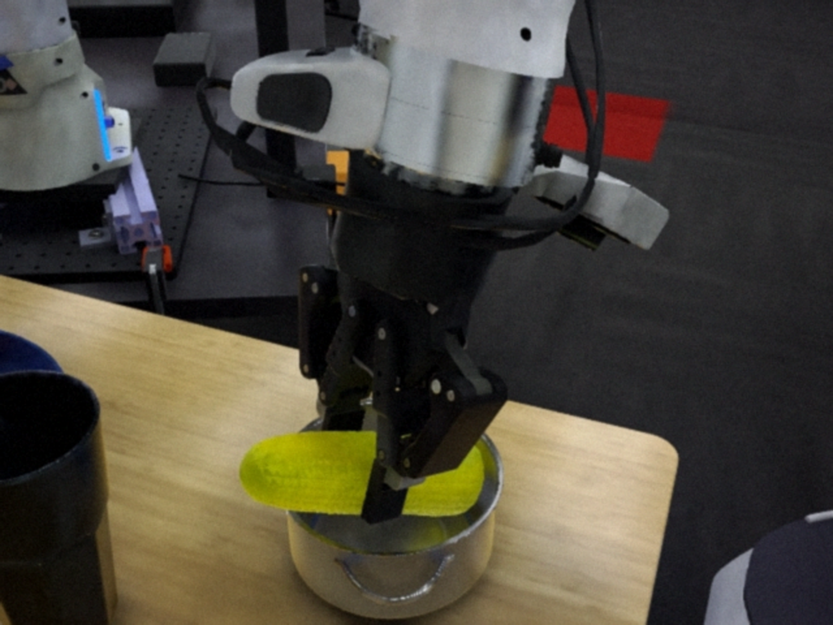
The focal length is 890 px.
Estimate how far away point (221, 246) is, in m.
0.976
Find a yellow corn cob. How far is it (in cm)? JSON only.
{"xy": [279, 466], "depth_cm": 40.5}
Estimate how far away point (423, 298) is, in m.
0.378
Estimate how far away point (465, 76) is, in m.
0.335
